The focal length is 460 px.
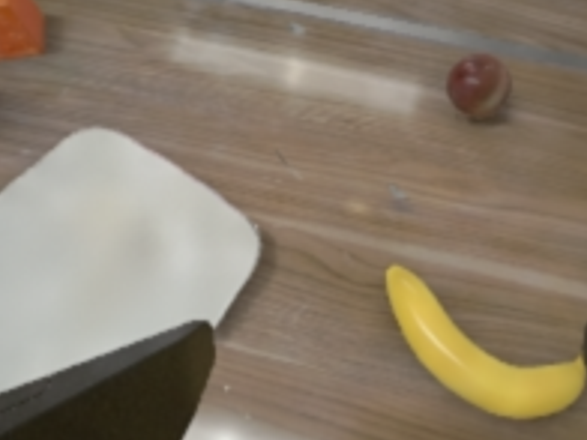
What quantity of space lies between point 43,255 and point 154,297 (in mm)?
96

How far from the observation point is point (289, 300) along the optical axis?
0.359m

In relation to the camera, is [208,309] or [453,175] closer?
[208,309]

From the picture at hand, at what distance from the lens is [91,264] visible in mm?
393

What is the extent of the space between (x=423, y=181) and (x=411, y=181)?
0.011m

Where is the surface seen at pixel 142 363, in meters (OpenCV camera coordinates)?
(-0.024, 0.025, 0.085)

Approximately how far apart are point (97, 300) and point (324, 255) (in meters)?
0.170

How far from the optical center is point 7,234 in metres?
0.411

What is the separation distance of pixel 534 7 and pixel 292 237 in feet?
1.268

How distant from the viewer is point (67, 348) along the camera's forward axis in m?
0.360

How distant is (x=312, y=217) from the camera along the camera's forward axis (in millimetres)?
393

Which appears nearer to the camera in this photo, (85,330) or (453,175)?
(85,330)

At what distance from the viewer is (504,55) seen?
18.01 inches

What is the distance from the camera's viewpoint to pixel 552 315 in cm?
31.8

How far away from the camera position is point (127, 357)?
0.087 metres

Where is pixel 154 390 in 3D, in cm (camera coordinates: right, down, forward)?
(-2.3, 3.1, 8.8)

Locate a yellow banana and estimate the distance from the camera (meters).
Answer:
(546,381), 0.269 meters
